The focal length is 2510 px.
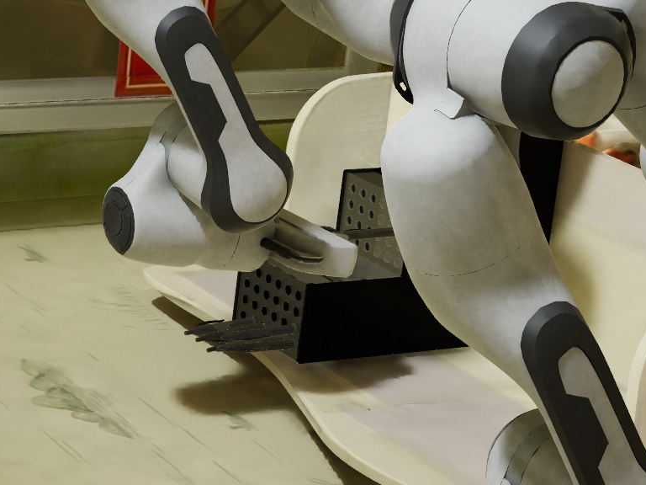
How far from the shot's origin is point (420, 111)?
190.8cm

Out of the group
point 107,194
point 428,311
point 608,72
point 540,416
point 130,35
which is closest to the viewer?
point 608,72

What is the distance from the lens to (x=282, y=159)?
2530 millimetres

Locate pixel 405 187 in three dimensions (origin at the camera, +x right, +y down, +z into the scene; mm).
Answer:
(62, -42, 1891)

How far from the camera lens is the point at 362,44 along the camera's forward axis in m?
2.524

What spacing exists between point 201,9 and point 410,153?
61.6cm

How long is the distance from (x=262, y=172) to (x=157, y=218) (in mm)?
136

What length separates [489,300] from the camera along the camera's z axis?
1.925 m

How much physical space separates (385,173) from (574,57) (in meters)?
0.180

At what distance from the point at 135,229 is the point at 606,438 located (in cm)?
74.8

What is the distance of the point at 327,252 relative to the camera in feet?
8.669

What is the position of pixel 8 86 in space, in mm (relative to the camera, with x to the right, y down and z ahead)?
(-389, -193, 3098)

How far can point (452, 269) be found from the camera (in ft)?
6.281

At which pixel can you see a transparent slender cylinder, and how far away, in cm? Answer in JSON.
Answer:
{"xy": [370, 233], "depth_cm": 279.1}

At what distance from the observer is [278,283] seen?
280.8cm

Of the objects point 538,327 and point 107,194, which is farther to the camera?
point 107,194

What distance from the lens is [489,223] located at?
1897 millimetres

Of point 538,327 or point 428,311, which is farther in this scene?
point 428,311
